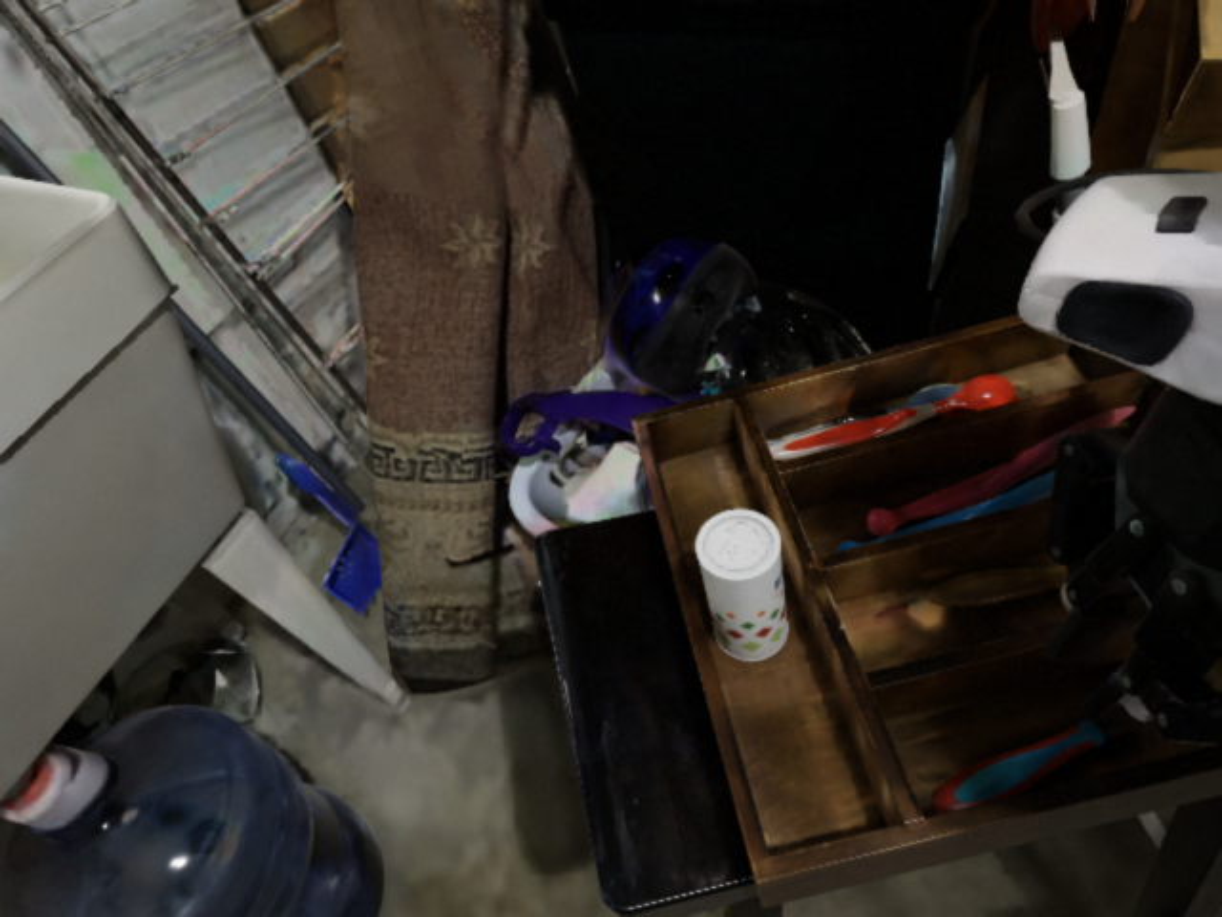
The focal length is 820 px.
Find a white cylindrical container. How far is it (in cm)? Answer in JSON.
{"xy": [755, 572], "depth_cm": 39.4}
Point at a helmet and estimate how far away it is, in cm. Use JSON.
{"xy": [682, 297], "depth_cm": 95.5}
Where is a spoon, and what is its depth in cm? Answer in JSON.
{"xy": [781, 434], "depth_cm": 55.2}
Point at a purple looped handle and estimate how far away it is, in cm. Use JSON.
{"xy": [613, 402], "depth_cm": 109.8}
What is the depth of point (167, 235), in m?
1.149
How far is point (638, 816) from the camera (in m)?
0.414
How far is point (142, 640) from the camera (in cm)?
126.0
